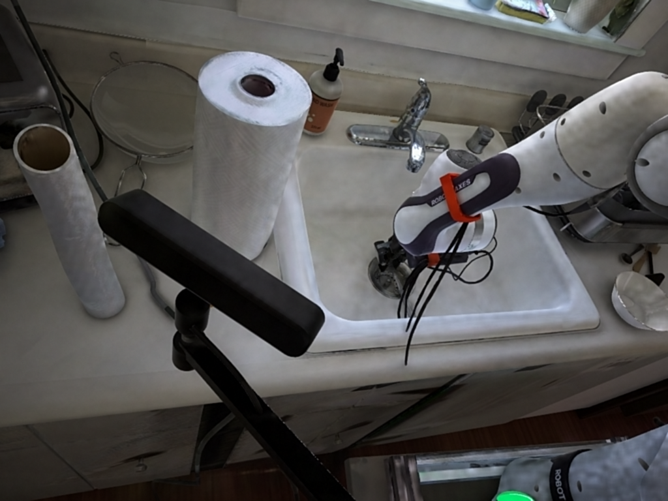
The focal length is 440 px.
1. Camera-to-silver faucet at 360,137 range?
94.5 centimeters
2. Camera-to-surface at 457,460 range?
73.1 centimeters
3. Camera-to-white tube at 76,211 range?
43.0 centimeters
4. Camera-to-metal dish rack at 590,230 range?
90.7 centimeters
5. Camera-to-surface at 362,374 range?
67.3 centimeters
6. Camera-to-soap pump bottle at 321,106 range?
85.2 centimeters
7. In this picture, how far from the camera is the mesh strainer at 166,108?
82.0 centimeters
